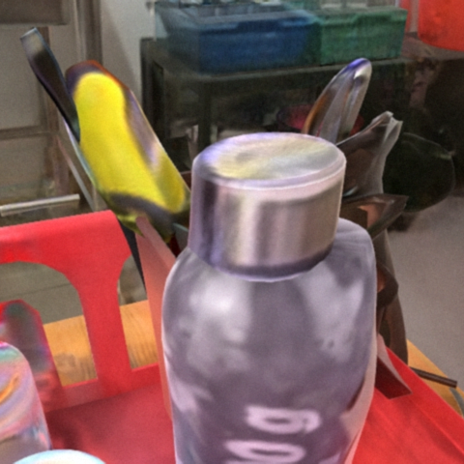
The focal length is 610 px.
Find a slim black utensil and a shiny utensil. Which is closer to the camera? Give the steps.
Slim black utensil: at (43, 53), depth ≈ 27.9 cm
Shiny utensil: at (341, 98), depth ≈ 24.5 cm
Compare the depths: 24.5 < 27.9
Answer: shiny utensil
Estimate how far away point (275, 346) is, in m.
0.168
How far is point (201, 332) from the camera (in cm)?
17.2
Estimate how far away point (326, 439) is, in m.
0.183
